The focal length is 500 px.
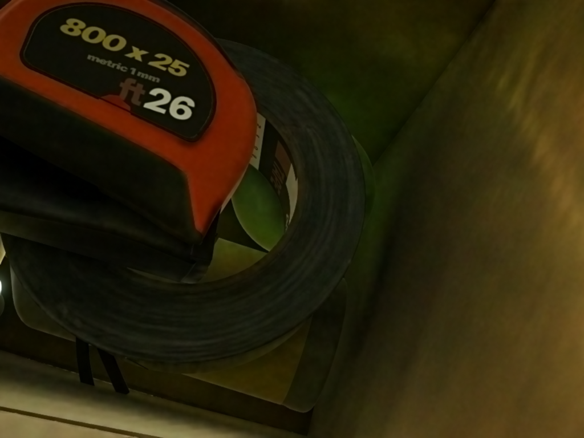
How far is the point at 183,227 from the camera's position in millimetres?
133

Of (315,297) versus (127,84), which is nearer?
(127,84)

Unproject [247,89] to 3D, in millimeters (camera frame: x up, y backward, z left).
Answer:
(39, -153, 14)

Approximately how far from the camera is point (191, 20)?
15.1cm

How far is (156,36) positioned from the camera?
14.4 cm

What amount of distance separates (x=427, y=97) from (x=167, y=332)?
0.155 meters

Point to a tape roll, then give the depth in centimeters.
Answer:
[309, 190], 18.1 centimeters

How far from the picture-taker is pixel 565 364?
70mm

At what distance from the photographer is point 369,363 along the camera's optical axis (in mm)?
166

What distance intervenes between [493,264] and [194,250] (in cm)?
7.6

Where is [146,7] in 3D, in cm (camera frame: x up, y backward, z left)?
(6.2, -14.7, 4.3)

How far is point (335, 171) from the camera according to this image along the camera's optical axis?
18.5 cm

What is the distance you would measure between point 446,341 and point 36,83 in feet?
0.388

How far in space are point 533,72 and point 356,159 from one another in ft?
0.241

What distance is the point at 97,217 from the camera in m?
0.132

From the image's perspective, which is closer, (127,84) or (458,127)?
(127,84)

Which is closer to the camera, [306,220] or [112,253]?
[112,253]

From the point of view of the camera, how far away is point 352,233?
0.177 meters
